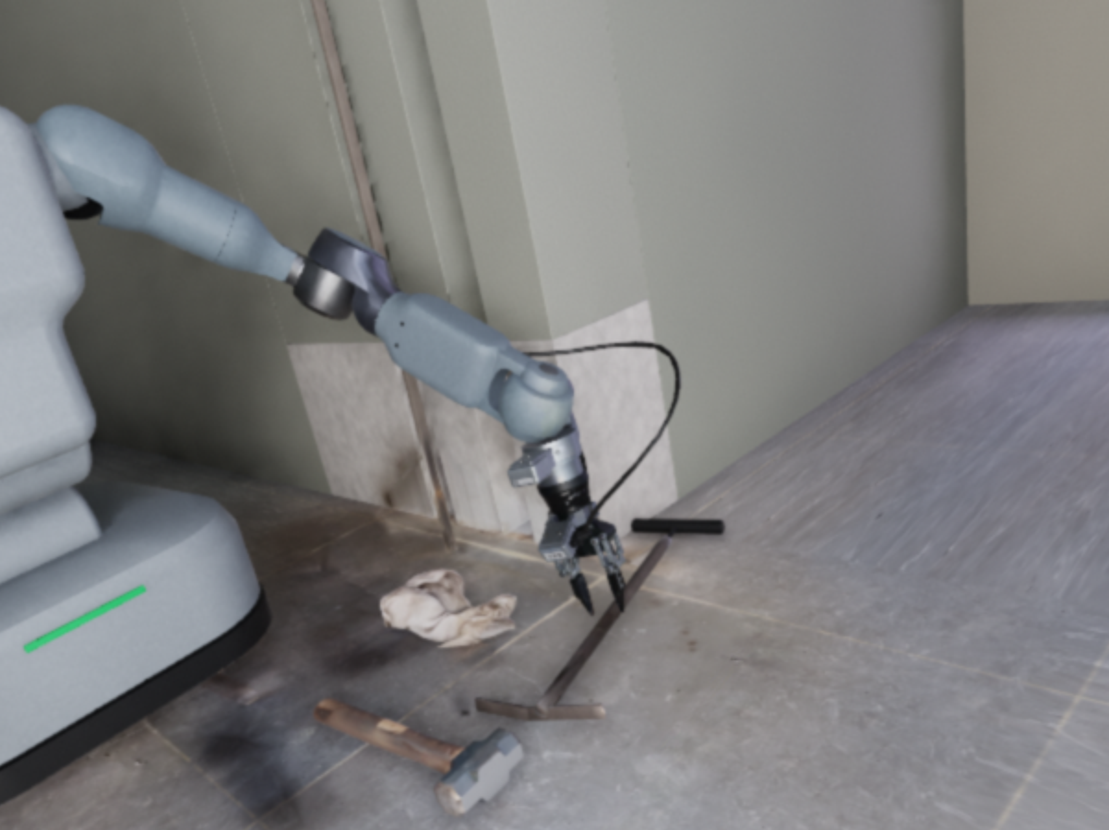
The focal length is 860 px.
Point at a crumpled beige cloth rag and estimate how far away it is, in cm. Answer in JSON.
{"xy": [445, 611], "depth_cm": 125.4}
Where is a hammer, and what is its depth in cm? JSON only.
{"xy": [471, 784], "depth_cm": 89.2}
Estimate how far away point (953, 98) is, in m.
2.036
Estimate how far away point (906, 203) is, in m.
1.953
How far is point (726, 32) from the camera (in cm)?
144.0
